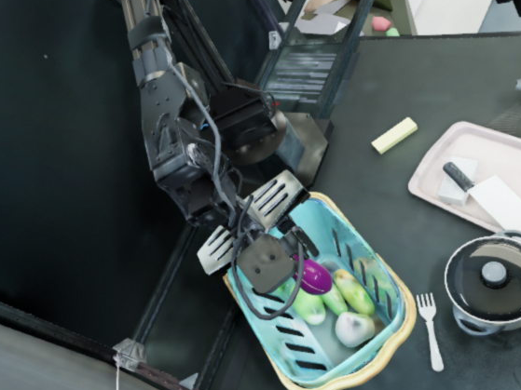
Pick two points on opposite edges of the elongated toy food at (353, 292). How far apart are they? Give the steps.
Real size ≈ 8.2 cm
Edge pixels: (334, 273), (373, 312)
Size in the image = √((373 - 334)² + (312 - 273)²) = 55 px
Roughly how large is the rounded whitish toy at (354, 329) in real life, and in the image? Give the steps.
Real size ≈ 5.3 cm
Edge pixels: (335, 329), (374, 329)
Size in the image = 374 - 335 = 39 px
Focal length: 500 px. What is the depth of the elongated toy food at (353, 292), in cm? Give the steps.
Distance from the camera = focal length · real size / size in the image = 500 · 8.2 / 55 = 74.5 cm
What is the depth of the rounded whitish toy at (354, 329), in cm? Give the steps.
Distance from the camera = focal length · real size / size in the image = 500 · 5.3 / 39 = 67.9 cm
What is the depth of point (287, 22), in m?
1.12
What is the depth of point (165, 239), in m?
1.01
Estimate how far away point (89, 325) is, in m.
0.83
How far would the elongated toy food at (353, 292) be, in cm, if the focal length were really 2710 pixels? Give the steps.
Distance from the camera = focal length · real size / size in the image = 2710 · 8.2 / 55 = 404.0 cm
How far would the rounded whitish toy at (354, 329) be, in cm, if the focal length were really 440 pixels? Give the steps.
Distance from the camera = focal length · real size / size in the image = 440 · 5.3 / 39 = 59.8 cm
